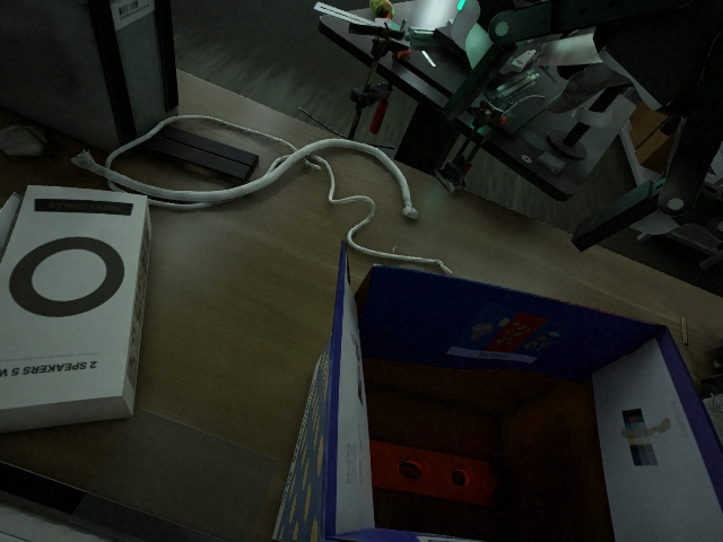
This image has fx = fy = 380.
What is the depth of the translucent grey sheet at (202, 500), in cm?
32.8
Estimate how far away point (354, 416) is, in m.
0.205
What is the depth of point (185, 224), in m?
0.500
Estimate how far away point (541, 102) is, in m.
0.806
